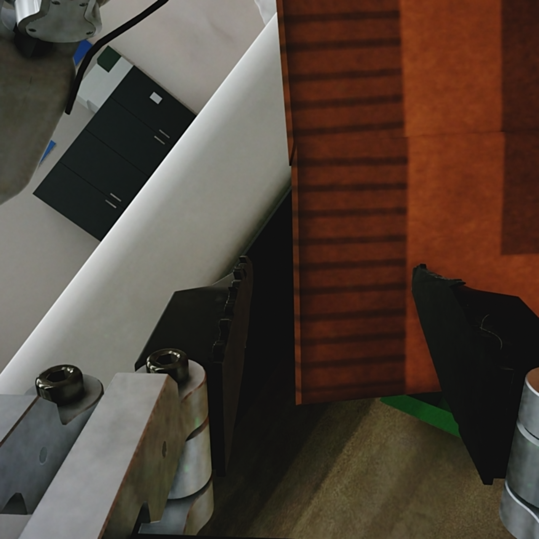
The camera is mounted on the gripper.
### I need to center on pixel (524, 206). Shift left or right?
right

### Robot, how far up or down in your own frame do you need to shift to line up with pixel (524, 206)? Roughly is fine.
up 1cm

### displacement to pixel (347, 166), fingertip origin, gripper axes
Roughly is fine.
right 0cm, up 2cm, forward 2cm

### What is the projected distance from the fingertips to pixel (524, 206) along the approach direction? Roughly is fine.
~3cm

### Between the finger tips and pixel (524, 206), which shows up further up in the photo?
pixel (524, 206)

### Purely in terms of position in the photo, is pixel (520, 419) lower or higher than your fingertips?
lower

